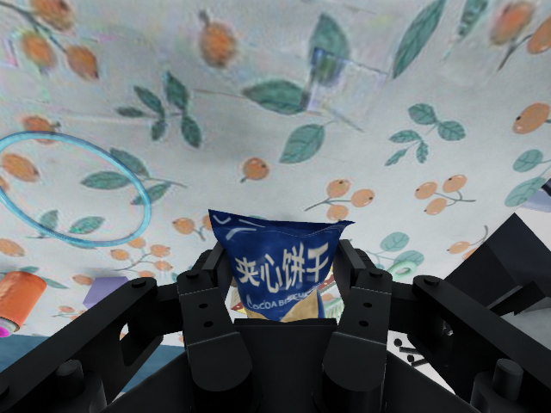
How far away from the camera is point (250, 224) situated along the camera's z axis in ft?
0.43

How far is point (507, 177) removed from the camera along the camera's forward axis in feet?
0.85

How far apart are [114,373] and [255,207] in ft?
0.65

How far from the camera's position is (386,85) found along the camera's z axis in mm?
203

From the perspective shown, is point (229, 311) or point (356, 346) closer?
point (356, 346)

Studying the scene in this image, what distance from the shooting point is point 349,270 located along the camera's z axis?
0.12m

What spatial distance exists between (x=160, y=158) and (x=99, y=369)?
18.5cm

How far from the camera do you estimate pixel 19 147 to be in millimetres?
231

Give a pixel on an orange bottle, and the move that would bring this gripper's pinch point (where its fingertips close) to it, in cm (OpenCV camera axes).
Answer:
(17, 291), offset (-29.0, 6.6, 16.8)

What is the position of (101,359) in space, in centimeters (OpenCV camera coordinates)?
(-4.9, 4.3, 8.2)

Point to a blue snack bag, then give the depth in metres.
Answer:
(284, 286), 0.148 metres

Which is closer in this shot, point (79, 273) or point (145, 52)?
point (145, 52)

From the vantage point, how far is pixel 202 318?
0.08 metres

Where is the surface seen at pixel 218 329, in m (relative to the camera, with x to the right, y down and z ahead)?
(-0.014, 0.031, 0.074)

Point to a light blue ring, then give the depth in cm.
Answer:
[67, 138], 22.1 cm

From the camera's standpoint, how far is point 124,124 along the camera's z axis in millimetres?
219

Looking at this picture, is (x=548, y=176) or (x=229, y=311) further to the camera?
(x=229, y=311)

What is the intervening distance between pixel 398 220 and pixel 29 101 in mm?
323

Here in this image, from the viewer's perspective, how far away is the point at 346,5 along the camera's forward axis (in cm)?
17.3

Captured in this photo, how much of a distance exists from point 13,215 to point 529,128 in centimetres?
45.9
